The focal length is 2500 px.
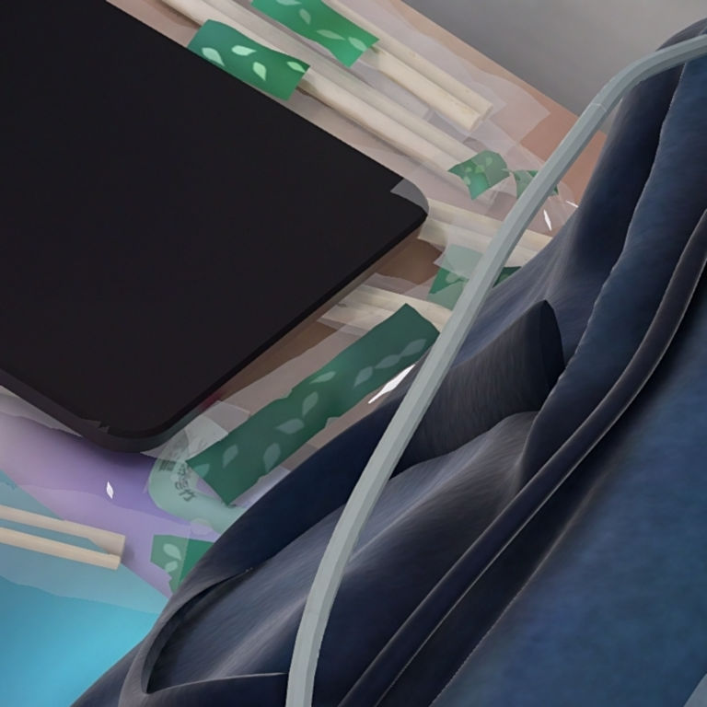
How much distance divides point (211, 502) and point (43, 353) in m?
0.05

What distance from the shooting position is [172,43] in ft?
1.87

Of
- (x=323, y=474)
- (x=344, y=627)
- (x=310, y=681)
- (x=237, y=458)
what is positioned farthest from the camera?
(x=237, y=458)

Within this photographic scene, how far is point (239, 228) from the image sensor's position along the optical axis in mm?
541

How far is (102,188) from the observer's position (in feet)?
1.78

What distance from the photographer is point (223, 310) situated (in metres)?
0.53

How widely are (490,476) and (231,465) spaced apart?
5.83 inches

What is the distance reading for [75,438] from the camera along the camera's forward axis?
1.689ft

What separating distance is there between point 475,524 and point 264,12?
0.25 m

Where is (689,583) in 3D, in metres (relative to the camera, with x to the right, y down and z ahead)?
(0.044, 0.030, 0.325)

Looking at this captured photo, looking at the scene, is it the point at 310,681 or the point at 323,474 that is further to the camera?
the point at 323,474

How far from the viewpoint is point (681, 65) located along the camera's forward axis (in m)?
0.43

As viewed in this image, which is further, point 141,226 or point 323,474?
point 141,226

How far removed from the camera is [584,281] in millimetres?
427

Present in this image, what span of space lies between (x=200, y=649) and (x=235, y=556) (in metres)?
0.03

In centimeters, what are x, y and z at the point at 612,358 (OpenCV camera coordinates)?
(3.8, 0.1, 36.5)

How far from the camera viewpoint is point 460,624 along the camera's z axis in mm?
342

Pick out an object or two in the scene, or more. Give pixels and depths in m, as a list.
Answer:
- wrapped chopsticks (353,39): 0.586 m
